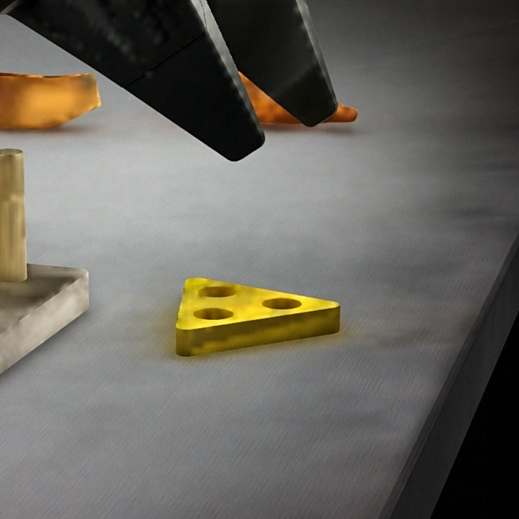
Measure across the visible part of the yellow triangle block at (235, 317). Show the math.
True span: about 4.8 cm
Endpoints: (177, 317), (340, 317)
Apparent span = 340 - 177 = 163 px
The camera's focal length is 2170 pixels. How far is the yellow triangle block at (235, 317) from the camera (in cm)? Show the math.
Distance = focal length * true span / apparent span = 2170 * 4.8 / 163 = 63.9 cm
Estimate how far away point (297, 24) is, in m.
0.652
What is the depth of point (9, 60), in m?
1.049
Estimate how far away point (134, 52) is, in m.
0.575
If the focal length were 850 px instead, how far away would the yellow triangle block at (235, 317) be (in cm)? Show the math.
Distance = focal length * true span / apparent span = 850 * 4.8 / 163 = 25.0 cm
